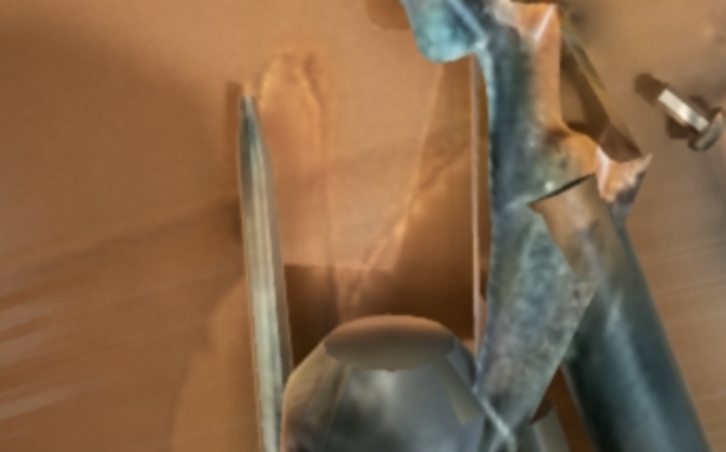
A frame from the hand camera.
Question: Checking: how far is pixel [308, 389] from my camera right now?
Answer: 12.9 cm

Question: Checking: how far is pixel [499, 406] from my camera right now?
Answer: 12.8 cm

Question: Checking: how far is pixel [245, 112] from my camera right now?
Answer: 13.6 cm

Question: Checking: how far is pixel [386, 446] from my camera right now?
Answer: 12.3 cm

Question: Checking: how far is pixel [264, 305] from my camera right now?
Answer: 14.1 cm

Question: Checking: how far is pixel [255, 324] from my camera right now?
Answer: 14.2 cm

